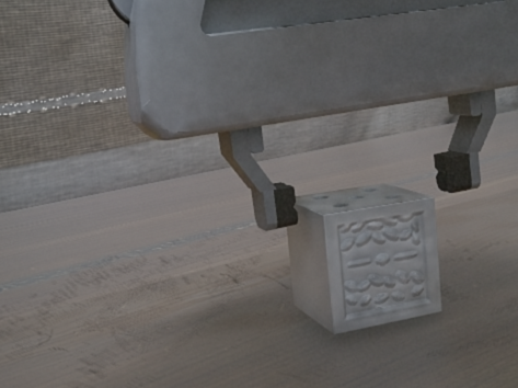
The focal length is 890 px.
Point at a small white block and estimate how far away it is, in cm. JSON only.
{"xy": [370, 237], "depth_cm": 38.6}
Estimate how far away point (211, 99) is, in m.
0.358
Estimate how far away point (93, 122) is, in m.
0.861
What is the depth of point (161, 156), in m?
0.917
